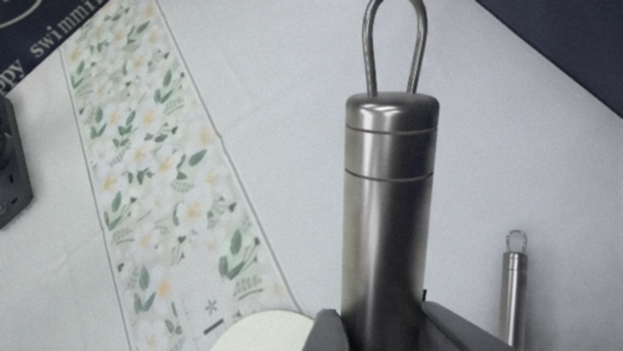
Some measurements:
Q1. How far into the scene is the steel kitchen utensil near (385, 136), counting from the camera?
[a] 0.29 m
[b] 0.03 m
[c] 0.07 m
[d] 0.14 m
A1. [c]

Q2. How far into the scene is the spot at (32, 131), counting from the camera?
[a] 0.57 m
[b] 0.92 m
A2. [a]

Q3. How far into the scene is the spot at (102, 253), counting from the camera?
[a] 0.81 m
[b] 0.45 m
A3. [b]

